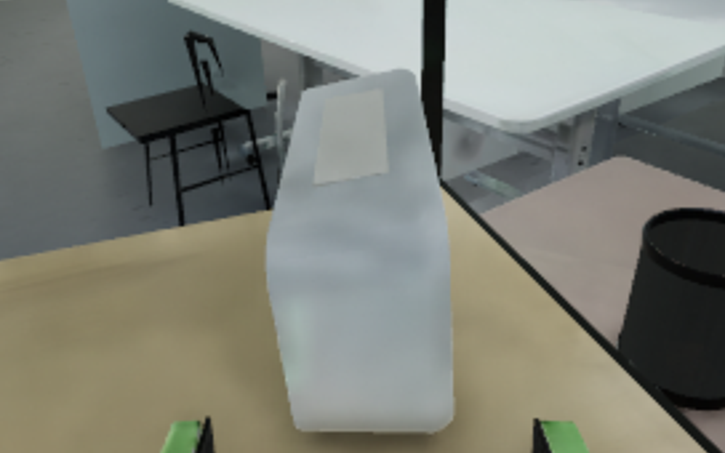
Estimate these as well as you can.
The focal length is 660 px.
What's the depth of the surface at [694, 14] in this frame?
Answer:
Roughly 159.8 centimeters.
camera to the surface at [270, 403] distance pls
Answer:
Roughly 20.5 centimeters.
What's the range from the camera to the surface at [449, 19]?
Answer:
Roughly 134.2 centimeters.
